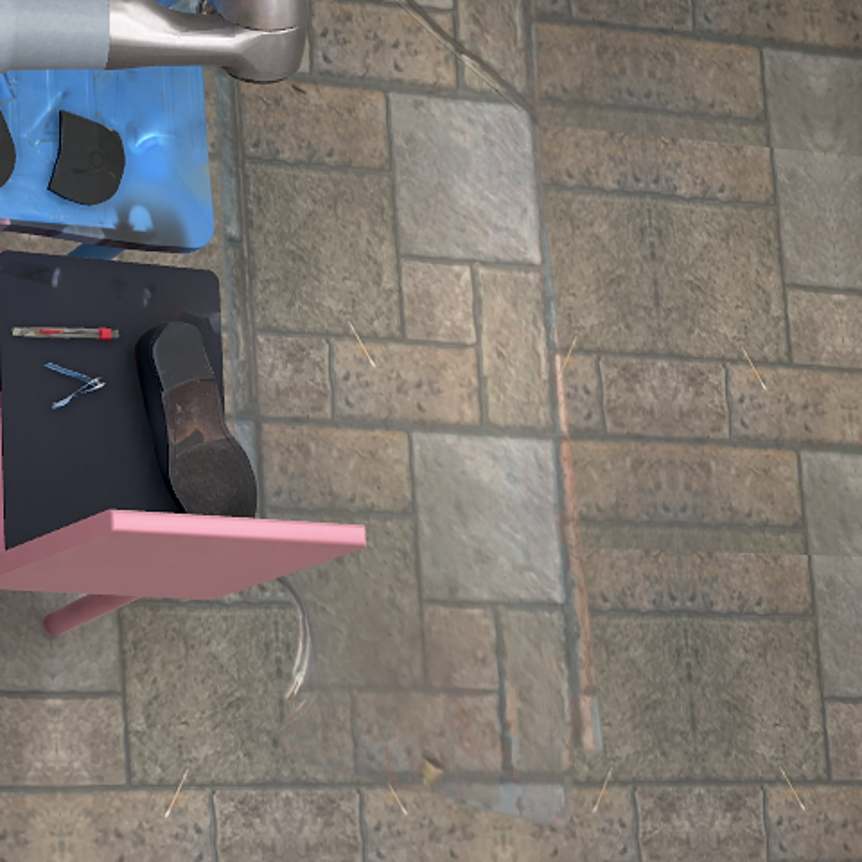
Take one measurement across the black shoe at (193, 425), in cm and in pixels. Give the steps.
Actual size ≈ 8.7 cm
Endpoints: (152, 442), (222, 414)
Size in the image = √((222 - 152)² + (442 - 414)²) = 75 px
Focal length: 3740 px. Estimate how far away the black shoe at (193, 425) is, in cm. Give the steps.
Depth = focal length × actual size / size in the image = 3740 × 8.7 / 75 = 433.8 cm
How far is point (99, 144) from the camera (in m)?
4.356
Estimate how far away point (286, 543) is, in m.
4.052
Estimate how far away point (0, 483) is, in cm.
426.1
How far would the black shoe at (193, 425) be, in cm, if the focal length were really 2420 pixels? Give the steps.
Depth = focal length × actual size / size in the image = 2420 × 8.7 / 75 = 280.7 cm
